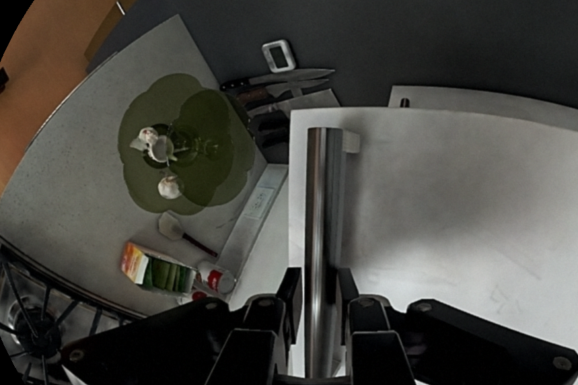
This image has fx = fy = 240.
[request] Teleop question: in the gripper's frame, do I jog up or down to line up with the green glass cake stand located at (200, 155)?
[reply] up
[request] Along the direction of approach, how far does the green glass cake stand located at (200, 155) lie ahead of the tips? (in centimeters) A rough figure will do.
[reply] 26 cm
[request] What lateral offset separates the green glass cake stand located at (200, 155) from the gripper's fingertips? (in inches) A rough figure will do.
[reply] 8 in left
